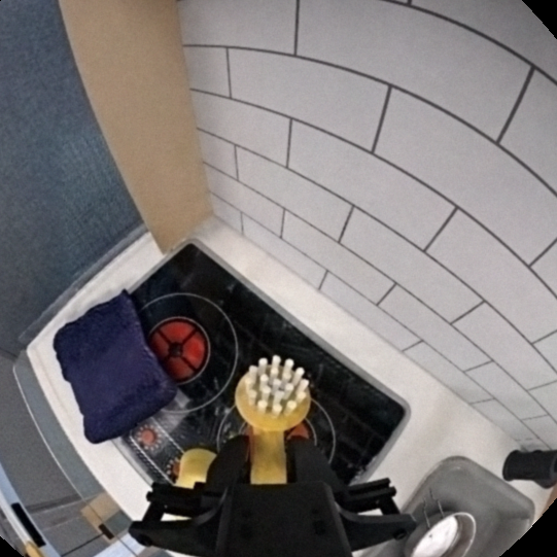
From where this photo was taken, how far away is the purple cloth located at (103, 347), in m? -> 0.180
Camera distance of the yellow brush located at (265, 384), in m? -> 0.126
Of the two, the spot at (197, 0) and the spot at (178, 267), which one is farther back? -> spot at (178, 267)
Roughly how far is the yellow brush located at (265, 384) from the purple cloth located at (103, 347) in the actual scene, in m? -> 0.152
